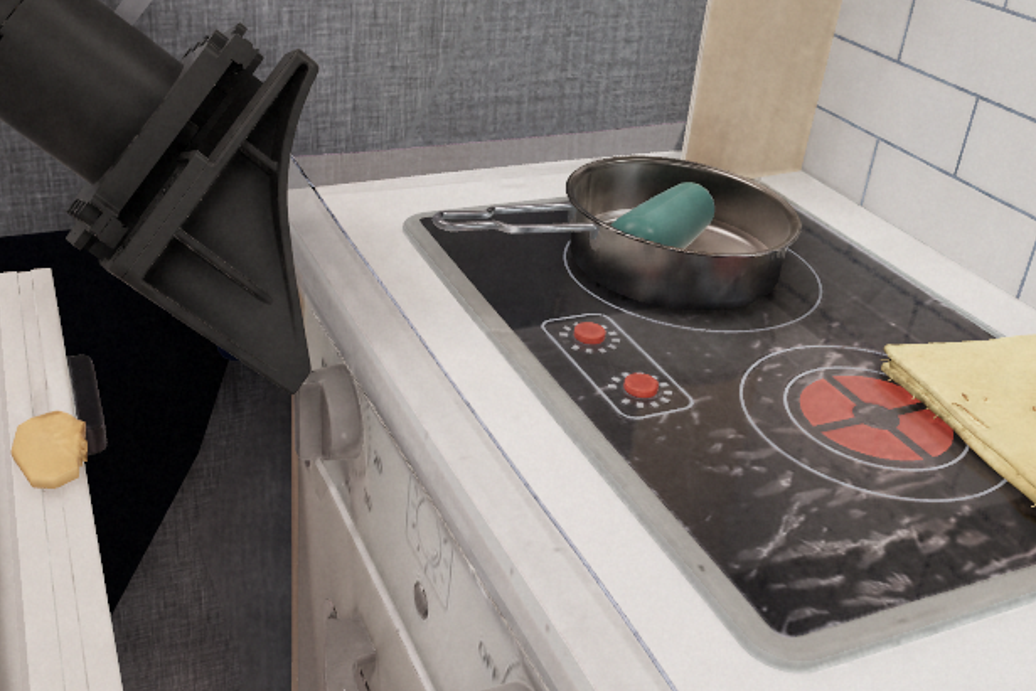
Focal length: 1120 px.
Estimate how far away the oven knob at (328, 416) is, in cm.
46.3
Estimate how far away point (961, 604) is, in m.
0.303
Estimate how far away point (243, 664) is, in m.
0.776
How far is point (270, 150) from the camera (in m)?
0.402
